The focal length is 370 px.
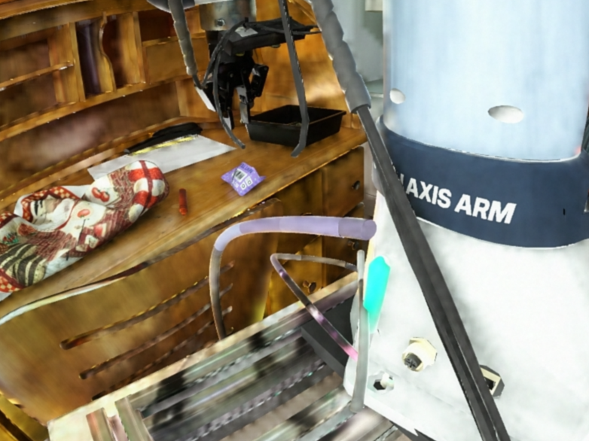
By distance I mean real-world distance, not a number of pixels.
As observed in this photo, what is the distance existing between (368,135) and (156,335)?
0.317 m

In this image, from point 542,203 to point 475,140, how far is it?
3.8 cm

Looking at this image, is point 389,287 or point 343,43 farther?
point 389,287

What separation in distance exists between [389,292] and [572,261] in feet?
0.300

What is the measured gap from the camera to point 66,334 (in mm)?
270

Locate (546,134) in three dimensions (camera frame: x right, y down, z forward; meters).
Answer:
(0.099, -0.036, 0.119)

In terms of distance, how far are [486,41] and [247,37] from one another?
410mm

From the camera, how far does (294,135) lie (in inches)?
27.66

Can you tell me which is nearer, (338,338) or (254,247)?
(338,338)

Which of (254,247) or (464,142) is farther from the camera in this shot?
(254,247)

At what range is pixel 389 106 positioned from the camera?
164 mm

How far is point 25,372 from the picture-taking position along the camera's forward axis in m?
0.252

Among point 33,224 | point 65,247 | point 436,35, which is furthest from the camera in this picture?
point 33,224

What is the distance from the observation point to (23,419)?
31.2 cm

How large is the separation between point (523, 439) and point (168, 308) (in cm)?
32.7

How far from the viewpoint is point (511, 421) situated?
5.60 inches

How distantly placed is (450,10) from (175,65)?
2.478 ft

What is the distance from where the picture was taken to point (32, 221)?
0.463 metres

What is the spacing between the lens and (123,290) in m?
0.294

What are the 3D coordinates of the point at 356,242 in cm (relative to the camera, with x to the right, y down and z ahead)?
(15.1, 5.4, 88.1)

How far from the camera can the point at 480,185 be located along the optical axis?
5.17 inches

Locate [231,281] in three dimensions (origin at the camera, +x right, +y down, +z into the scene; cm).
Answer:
(-7.6, 7.3, 43.1)

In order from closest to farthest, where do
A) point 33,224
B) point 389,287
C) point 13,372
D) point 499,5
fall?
point 499,5 < point 389,287 < point 13,372 < point 33,224
